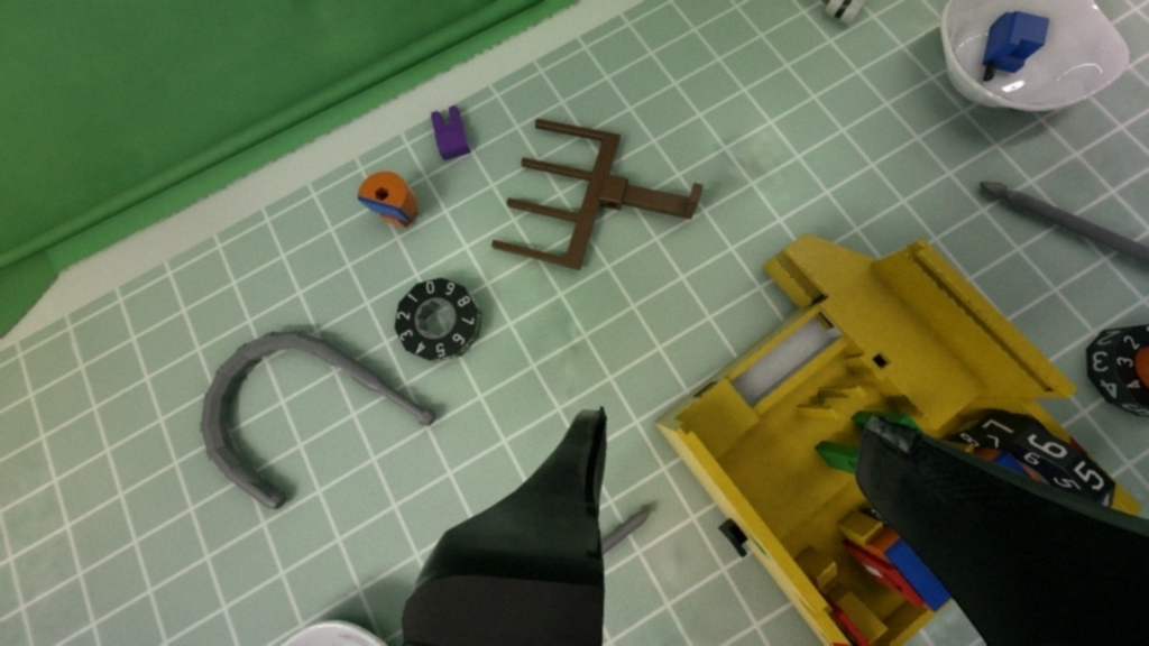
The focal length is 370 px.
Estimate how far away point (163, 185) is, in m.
0.340
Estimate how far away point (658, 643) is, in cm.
25.9
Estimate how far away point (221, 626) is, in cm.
27.5
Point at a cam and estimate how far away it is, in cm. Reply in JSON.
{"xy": [403, 200], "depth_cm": 29.4}
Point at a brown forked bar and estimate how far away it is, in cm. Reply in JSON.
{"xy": [599, 178], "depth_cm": 31.6}
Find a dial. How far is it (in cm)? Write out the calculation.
Pixel: (1121, 383)
Edges: (1117, 328), (1117, 407)
Span in the image = 407 - 328 = 79 px
Real span: about 5.7 cm
Depth = focal length * real span / span in the image = 370 * 5.7 / 79 = 26.7 cm
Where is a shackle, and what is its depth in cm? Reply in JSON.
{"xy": [222, 446], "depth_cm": 28.9}
